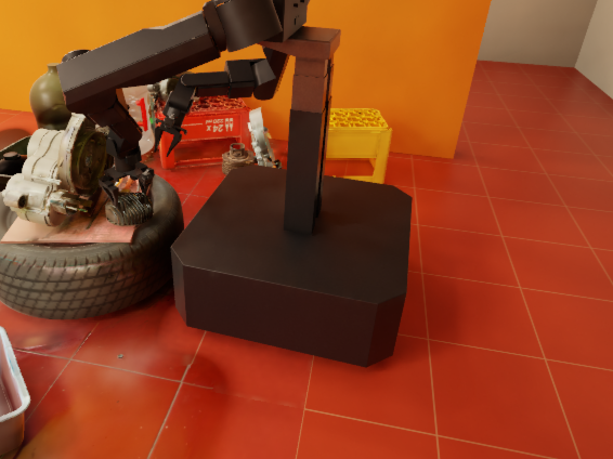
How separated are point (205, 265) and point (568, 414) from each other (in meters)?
0.935

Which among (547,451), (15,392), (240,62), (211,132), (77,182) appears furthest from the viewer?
(211,132)

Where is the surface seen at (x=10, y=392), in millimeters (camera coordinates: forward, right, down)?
(1125, -686, 377)

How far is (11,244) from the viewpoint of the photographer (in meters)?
1.291

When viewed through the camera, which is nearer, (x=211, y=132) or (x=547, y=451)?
(x=547, y=451)

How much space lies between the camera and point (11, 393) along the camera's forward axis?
1.115 metres

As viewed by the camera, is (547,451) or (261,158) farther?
(261,158)

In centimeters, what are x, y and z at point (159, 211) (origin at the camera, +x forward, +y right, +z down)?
(148.0, -44.5, -5.5)

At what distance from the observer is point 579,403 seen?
1294 millimetres

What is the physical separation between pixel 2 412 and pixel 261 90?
114.7 cm

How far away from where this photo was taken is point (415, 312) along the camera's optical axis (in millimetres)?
1520

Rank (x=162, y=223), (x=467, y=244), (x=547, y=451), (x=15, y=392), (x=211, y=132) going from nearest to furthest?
(x=15, y=392)
(x=547, y=451)
(x=162, y=223)
(x=467, y=244)
(x=211, y=132)

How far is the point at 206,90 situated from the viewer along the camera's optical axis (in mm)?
1553

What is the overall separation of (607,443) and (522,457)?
0.211 metres

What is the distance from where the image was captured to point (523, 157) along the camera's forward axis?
2.539m

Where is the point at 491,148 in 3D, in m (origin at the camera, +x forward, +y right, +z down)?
(2.606, 0.929, -0.413)

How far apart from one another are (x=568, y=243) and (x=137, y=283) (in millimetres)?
1517

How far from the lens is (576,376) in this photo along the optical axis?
1.367 m

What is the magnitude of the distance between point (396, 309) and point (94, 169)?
3.113 feet

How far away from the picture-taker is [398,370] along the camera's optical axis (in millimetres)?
1327

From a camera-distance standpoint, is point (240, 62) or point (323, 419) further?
point (240, 62)

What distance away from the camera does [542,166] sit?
2.465 metres

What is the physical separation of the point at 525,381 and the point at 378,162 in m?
1.073
